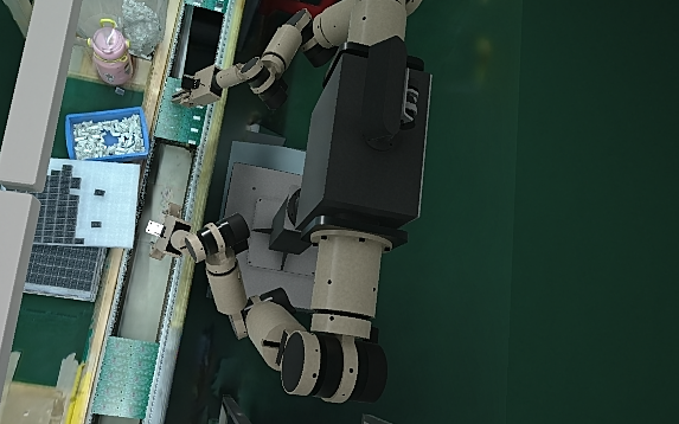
I'd like to know how much farther pixel (x=475, y=291) is than the green circuit board at pixel (x=114, y=383) from where the camera is.
(A) 0.8ft
(B) 2.2ft
(C) 3.8ft
(D) 1.3ft
Answer:
(C)
I'd like to know how much farther pixel (x=429, y=383) is than the blue bin at pixel (x=70, y=121) from where the camera is.
(A) 6.5ft
(B) 0.6ft
(C) 3.0ft
(D) 1.4ft
Answer:
(C)
I'd like to know how much farther pixel (x=535, y=123) is than the white foam sheet at pixel (x=108, y=174) from where the camera is.
(A) 4.7ft
(B) 8.2ft
Answer:
(A)
